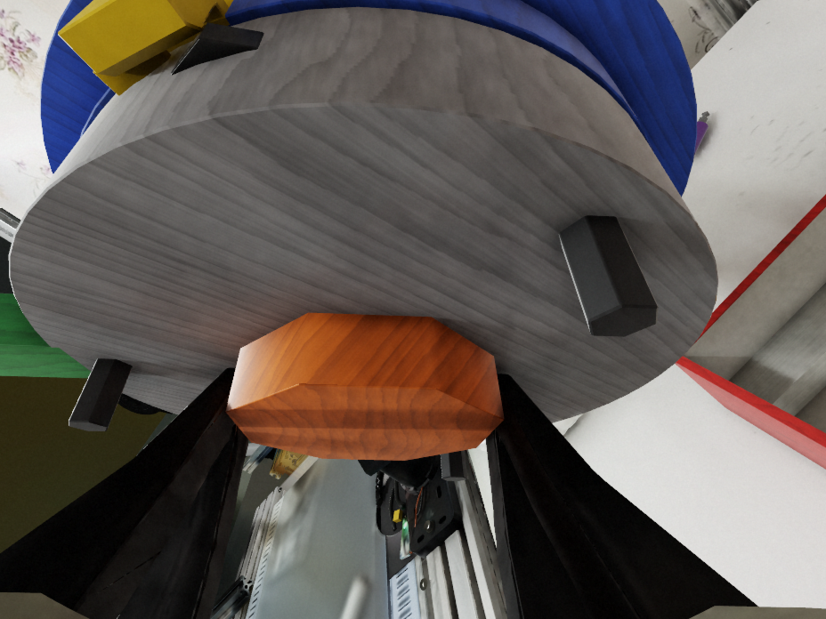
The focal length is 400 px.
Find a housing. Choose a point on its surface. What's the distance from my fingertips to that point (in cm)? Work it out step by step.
Where the fingertips would meet: pixel (368, 390), depth ~ 10.6 cm
Housing: pixel (483, 169), depth ~ 5.2 cm
Forward = object depth - fingertip depth = 5.2 - 10.6 = -5.4 cm
Right of the fingertips ~ 1.6 cm
Down from the fingertips ~ -4.4 cm
Distance = sqrt(forward**2 + right**2 + down**2) = sqrt((-5.4)**2 + 1.6**2 + (-4.4)**2) = 7.1 cm
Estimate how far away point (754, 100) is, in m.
0.46
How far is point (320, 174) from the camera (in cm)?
5.3
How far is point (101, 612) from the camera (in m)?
0.05
